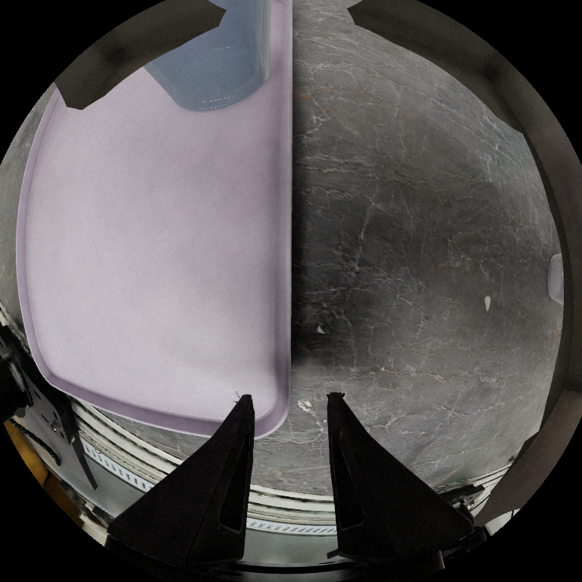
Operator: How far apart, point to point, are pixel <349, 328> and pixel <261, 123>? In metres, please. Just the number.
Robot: 0.126
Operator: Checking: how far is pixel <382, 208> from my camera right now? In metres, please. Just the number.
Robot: 0.109
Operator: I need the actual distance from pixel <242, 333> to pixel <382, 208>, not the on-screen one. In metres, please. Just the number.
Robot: 0.103
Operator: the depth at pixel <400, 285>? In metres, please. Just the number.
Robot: 0.116
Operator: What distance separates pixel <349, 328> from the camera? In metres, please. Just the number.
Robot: 0.119
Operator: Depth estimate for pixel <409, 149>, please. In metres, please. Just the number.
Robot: 0.103
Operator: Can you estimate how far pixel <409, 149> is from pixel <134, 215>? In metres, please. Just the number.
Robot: 0.173
